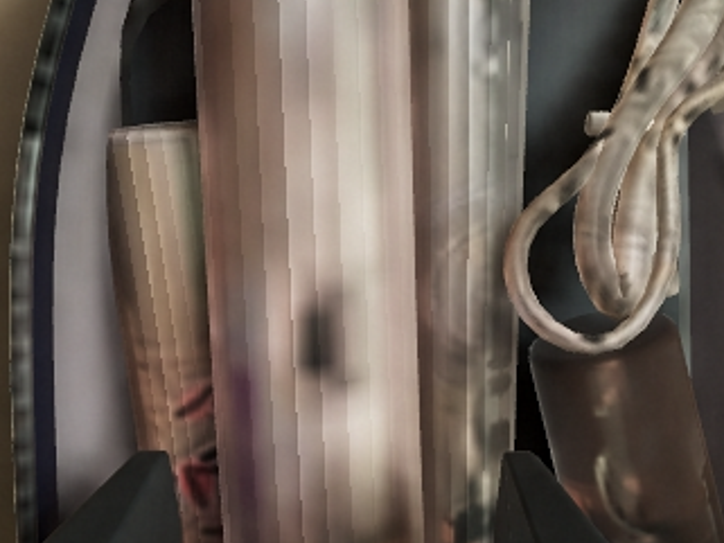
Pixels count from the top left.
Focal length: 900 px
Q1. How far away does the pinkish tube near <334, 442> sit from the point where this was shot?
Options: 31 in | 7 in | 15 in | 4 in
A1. 4 in

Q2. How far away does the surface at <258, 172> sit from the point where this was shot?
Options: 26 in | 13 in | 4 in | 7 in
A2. 4 in

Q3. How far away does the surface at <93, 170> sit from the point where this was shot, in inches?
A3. 4 in

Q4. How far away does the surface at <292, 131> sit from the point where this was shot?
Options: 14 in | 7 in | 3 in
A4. 3 in

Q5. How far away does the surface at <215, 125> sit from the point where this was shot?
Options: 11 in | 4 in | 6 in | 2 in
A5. 4 in

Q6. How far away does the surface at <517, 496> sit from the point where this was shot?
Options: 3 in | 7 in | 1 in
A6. 3 in

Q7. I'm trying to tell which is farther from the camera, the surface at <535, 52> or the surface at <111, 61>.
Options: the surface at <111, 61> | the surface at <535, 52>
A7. the surface at <535, 52>

